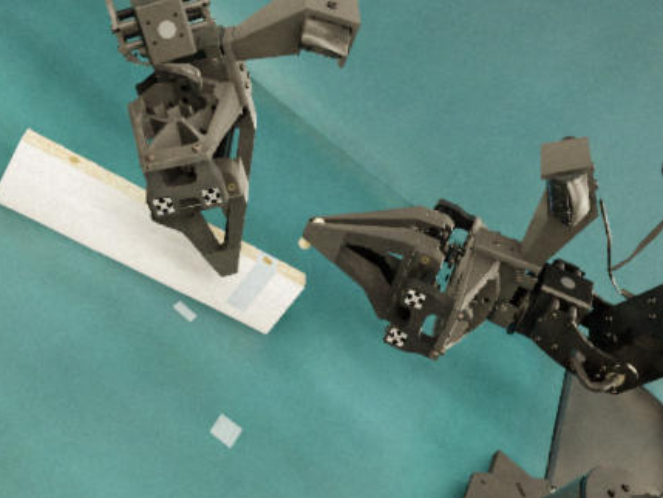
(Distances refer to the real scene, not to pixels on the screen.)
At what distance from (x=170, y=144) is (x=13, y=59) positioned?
298mm

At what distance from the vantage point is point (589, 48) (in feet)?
2.79

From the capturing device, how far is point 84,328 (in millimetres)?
529

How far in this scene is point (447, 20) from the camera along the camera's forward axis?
887mm

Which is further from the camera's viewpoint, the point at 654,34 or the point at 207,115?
the point at 654,34

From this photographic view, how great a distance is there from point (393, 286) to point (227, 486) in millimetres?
165

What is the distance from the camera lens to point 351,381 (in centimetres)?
65.8

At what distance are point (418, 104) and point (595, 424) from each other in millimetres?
385

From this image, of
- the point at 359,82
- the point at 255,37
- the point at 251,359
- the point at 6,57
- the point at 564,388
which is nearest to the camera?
the point at 255,37

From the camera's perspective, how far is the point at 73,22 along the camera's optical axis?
2.686 feet

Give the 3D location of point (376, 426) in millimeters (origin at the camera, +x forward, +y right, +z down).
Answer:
(635, 34, 134)

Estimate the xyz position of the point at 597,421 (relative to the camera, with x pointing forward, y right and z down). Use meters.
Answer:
(0.859, 0.270, 0.175)

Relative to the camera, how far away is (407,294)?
0.51m

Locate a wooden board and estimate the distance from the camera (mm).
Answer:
(150, 249), 591 mm

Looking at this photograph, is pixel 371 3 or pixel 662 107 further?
pixel 371 3

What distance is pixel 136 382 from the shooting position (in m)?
0.52

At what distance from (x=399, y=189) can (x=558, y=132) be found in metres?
0.18

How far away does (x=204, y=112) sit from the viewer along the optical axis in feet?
1.65
